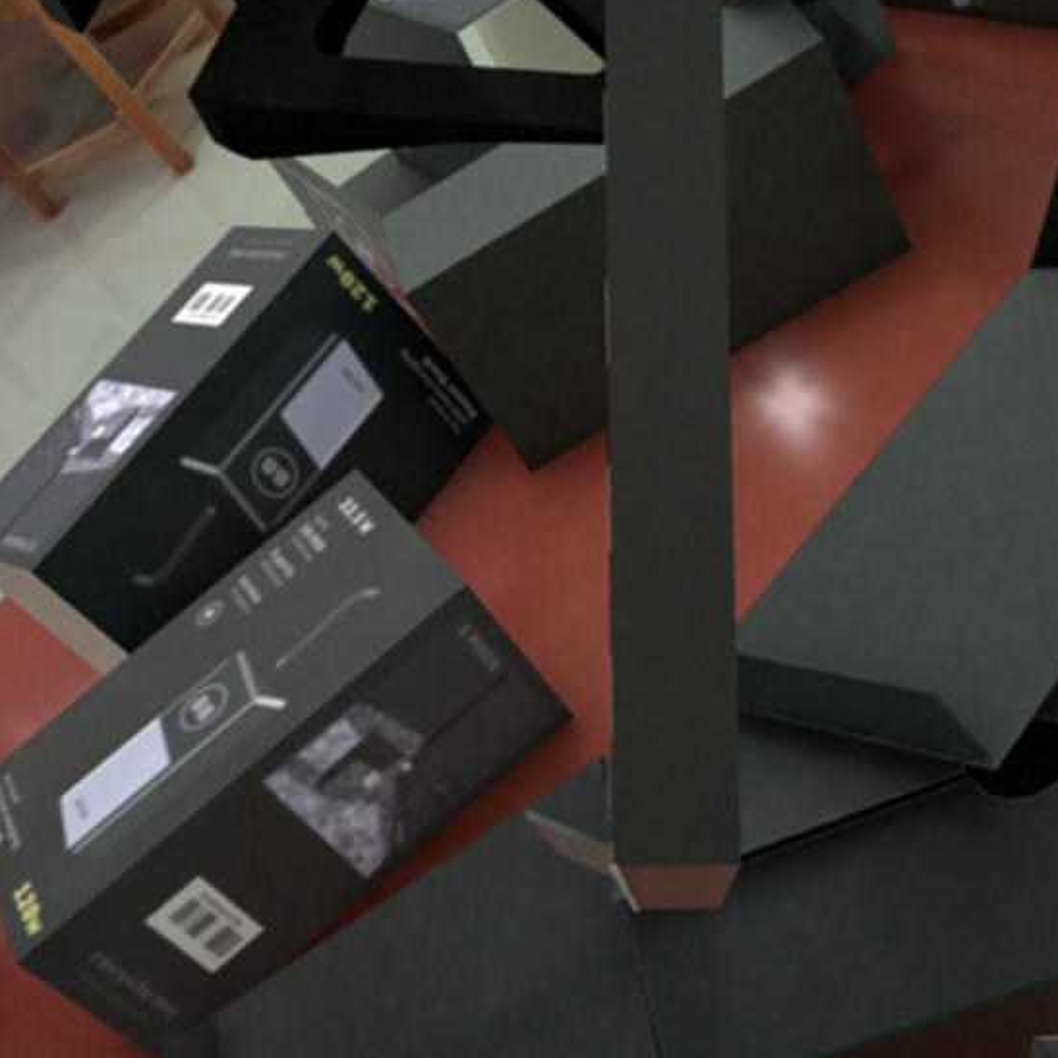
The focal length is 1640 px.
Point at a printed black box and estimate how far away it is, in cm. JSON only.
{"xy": [126, 910], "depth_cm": 50.5}
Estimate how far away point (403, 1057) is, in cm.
43.6
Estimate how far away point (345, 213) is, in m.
0.701
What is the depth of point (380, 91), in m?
0.259
